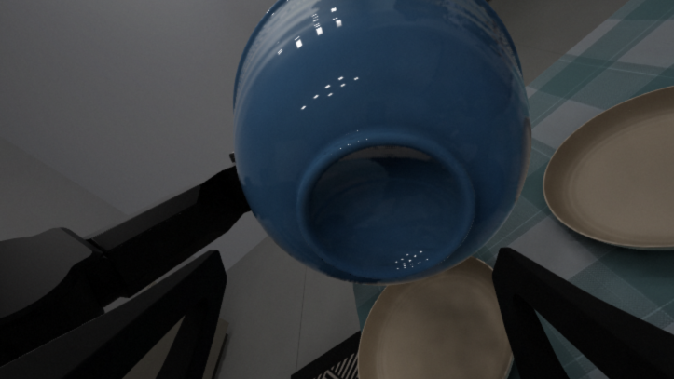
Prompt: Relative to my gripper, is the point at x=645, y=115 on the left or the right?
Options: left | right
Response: right

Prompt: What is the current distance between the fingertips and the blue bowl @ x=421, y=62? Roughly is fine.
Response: 3 inches

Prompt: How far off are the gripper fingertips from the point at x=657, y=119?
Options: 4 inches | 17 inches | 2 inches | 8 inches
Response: 17 inches

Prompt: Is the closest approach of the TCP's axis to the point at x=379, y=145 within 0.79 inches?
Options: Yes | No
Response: No

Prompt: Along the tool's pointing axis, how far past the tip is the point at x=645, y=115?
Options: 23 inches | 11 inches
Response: 11 inches

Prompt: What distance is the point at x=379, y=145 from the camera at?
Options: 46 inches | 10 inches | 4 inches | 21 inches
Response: 4 inches

